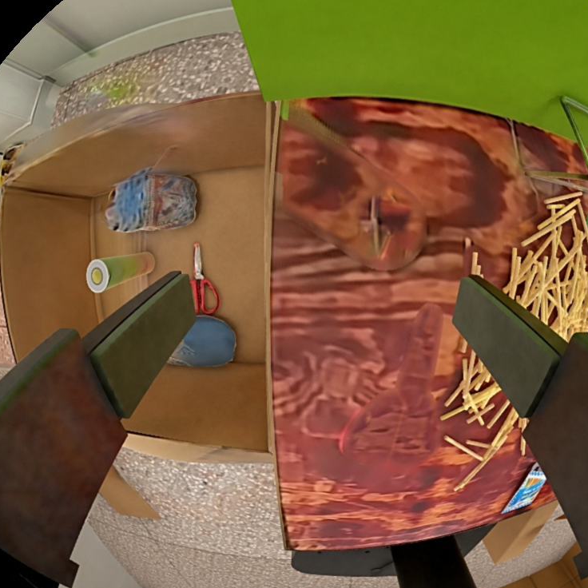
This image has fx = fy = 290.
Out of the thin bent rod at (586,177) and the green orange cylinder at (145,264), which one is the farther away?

My answer is the green orange cylinder.

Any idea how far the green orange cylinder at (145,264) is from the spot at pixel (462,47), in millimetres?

Around 617 millimetres.

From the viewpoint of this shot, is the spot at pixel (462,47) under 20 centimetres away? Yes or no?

yes

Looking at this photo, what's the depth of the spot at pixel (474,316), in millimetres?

Approximately 72 millimetres.

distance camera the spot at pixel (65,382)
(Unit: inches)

Roughly 1.5 inches.

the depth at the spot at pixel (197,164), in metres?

That's 0.510 metres.

